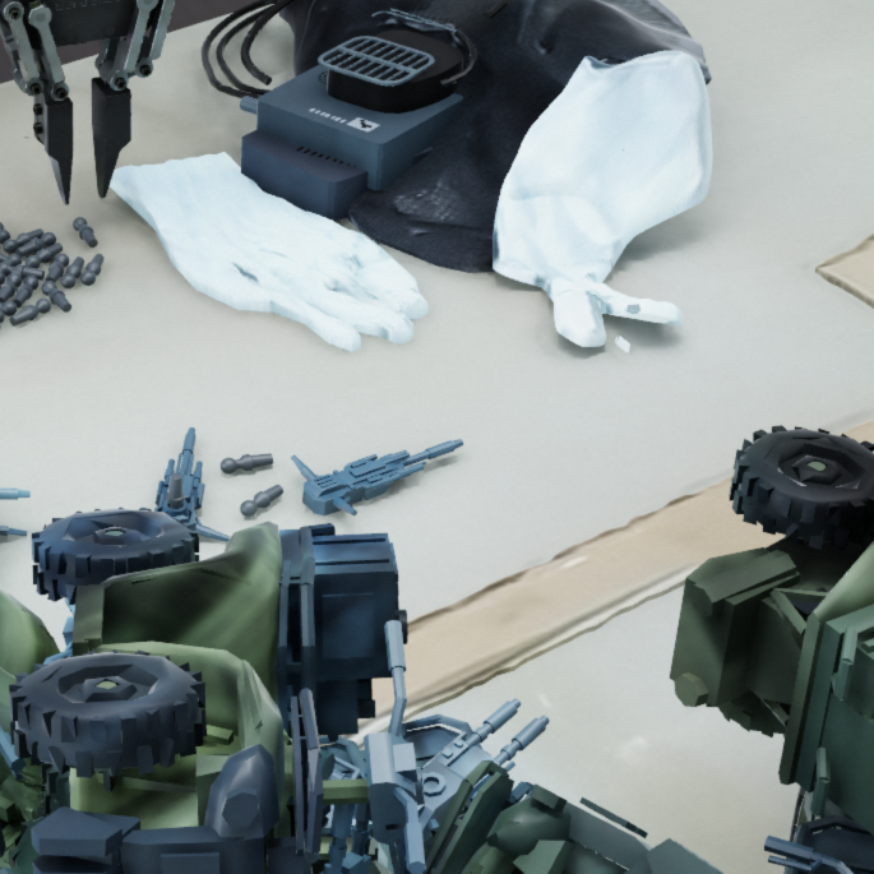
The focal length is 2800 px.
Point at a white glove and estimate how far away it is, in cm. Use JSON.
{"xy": [565, 212], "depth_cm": 133.7}
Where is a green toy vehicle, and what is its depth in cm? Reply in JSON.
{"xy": [223, 692], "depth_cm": 67.0}
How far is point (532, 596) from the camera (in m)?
1.128
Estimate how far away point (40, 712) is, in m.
0.631
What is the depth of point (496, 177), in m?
1.374
